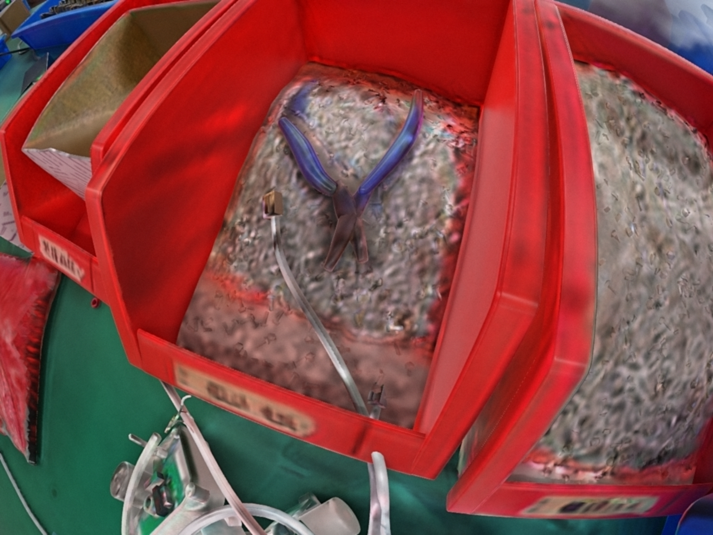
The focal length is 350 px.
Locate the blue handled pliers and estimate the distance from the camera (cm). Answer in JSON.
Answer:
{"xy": [353, 223], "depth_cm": 16.5}

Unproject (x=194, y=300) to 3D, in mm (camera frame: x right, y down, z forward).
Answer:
(-88, 18, 178)

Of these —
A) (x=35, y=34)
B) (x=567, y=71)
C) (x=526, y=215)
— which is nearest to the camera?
(x=526, y=215)

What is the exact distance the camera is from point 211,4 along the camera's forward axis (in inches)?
7.36

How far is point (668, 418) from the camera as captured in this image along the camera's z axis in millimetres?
108

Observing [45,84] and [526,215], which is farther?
[45,84]

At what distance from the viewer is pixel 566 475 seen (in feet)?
0.36

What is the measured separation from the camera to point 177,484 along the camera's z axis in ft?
0.45

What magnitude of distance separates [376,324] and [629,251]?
0.12 metres

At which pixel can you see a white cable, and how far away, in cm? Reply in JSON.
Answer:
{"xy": [131, 486], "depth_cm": 13.0}

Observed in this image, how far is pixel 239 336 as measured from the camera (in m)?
0.17

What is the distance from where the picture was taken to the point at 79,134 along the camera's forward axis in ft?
0.67

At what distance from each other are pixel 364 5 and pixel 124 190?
17.6 centimetres

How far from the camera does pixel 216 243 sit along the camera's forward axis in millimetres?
188

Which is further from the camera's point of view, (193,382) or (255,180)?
(255,180)

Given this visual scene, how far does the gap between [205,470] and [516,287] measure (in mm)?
165

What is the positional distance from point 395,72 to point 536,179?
17.8 centimetres

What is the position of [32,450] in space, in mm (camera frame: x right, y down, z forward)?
(-256, 144, 167)

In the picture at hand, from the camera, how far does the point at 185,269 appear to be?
0.558 ft
